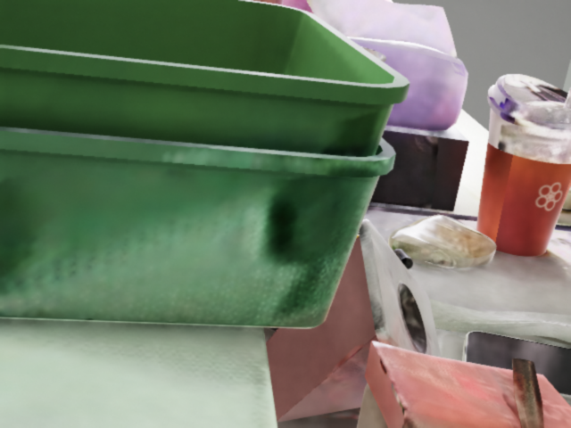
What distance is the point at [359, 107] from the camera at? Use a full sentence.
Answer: The point at [359, 107] appears at a camera distance of 10.2 inches.
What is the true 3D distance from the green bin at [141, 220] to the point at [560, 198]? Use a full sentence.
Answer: The point at [560, 198] lies at a distance from the green bin at [141, 220] of about 23.7 inches.
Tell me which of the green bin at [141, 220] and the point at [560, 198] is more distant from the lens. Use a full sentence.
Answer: In terms of distance to the camera, between the green bin at [141, 220] and the point at [560, 198] the larger belongs to the point at [560, 198].
